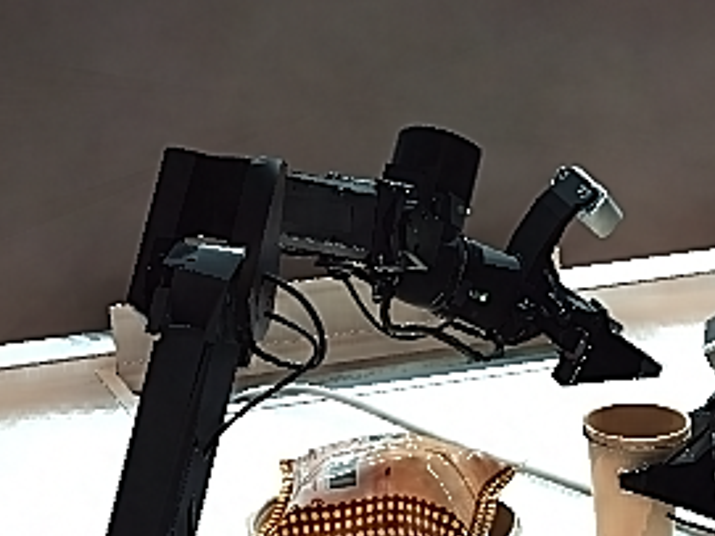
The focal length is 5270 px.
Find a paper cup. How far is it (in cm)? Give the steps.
Pixel: (613, 418)
Opposite edges: (583, 425), (690, 425)
Apparent size = 690 - 583 = 107 px
Real size ≈ 7.6 cm
Distance = focal length · real size / apparent size = 5270 · 7.6 / 107 = 374.3 cm
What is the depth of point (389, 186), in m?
3.512
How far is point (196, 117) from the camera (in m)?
4.068
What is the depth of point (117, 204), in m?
4.074
